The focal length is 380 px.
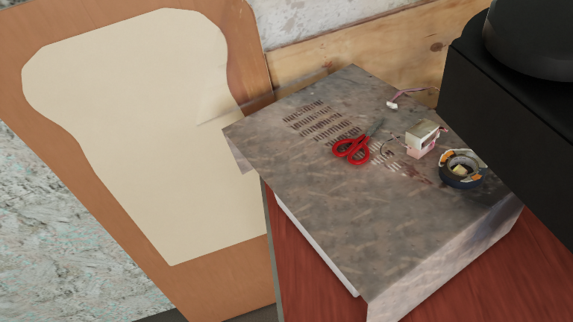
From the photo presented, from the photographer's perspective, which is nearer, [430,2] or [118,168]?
[430,2]

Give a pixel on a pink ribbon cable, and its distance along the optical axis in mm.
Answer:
(393, 106), 660 mm

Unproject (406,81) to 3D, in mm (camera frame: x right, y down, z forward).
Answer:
(286, -190, 905)

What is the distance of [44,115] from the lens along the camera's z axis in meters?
0.752

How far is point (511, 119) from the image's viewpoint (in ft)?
0.708

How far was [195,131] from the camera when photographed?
860 mm

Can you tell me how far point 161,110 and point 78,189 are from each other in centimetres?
29.0

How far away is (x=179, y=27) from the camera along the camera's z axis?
709 millimetres

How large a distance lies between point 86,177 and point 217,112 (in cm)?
33.7

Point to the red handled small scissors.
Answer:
[351,161]

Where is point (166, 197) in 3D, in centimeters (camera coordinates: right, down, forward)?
(-30.3, 9.2, 96.2)

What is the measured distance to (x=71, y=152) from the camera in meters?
0.820

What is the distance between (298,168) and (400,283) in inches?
9.37

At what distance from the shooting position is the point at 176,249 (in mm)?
1094

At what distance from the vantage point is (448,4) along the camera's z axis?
31.61 inches

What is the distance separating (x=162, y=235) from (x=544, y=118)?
998 millimetres

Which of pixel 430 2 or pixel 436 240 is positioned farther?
pixel 430 2

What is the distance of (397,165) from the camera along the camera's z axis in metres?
0.578

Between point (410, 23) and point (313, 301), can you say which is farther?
point (410, 23)

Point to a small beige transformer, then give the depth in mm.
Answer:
[424, 136], 541 mm
